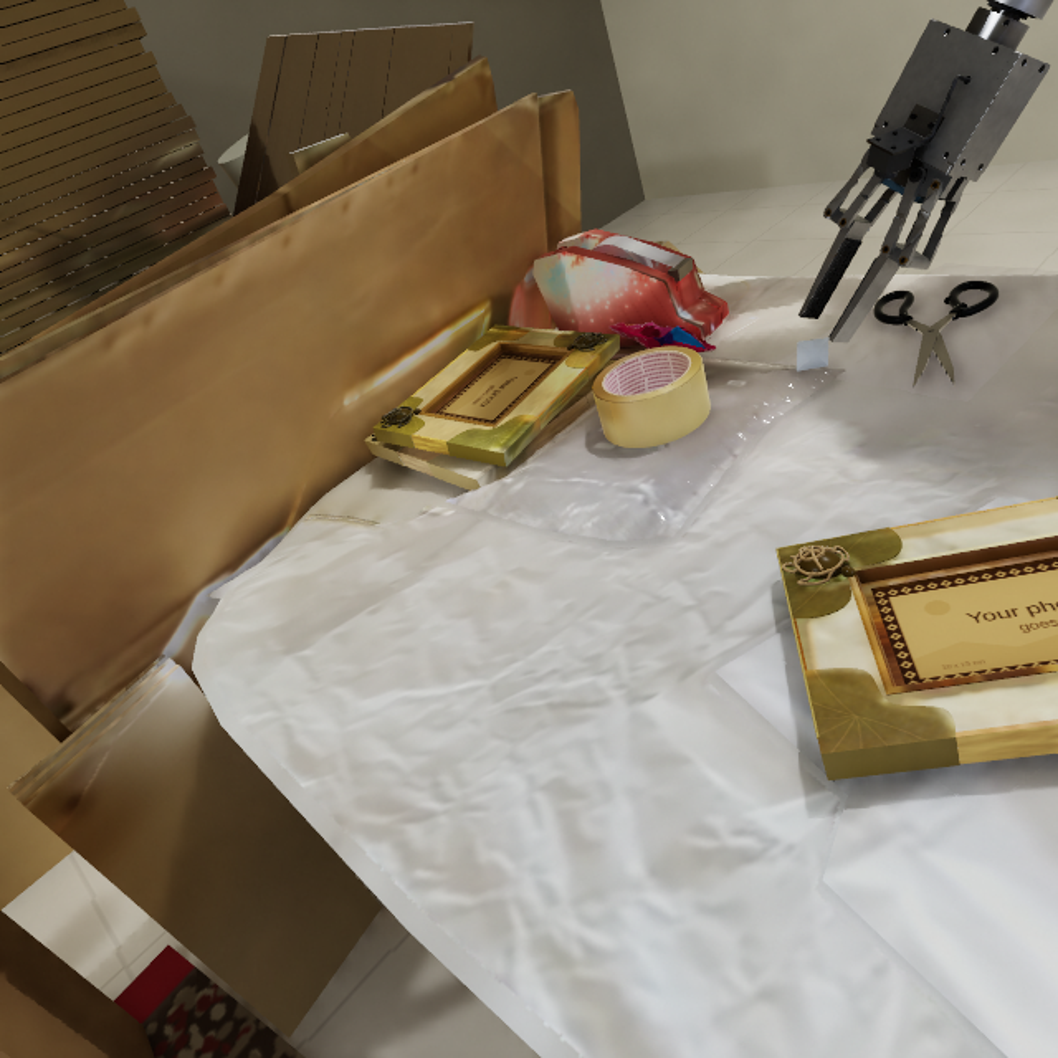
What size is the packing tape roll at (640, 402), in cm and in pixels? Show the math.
Physical span ≈ 9.4 cm
Opposite edges: (598, 410), (707, 383)
Span in the image = √((707 − 598)² + (410 − 383)²) = 112 px
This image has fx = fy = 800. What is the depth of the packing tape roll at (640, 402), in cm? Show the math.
Distance from the camera = focal length × physical span ÷ span in the image = 800 × 9.4 ÷ 112 = 67.1 cm
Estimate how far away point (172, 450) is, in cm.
70.3
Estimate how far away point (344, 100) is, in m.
1.096
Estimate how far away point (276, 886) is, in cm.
90.3
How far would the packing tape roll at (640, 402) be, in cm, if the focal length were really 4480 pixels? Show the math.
Distance from the camera = focal length × physical span ÷ span in the image = 4480 × 9.4 ÷ 112 = 376.0 cm
